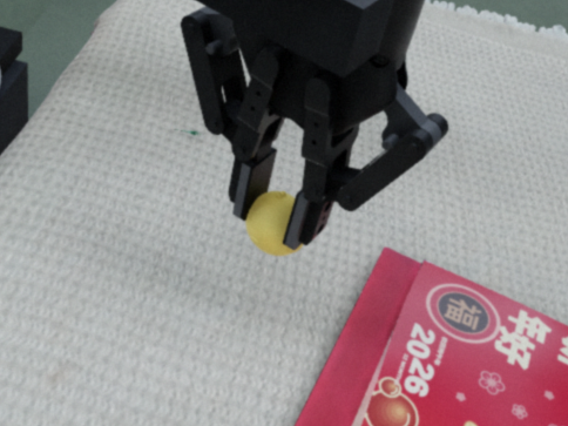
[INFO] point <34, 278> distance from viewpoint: 0.48 meters
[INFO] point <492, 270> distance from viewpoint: 0.57 meters
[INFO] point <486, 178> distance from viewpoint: 0.65 meters
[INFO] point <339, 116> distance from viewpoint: 0.36 meters
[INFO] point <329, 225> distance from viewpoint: 0.57 meters
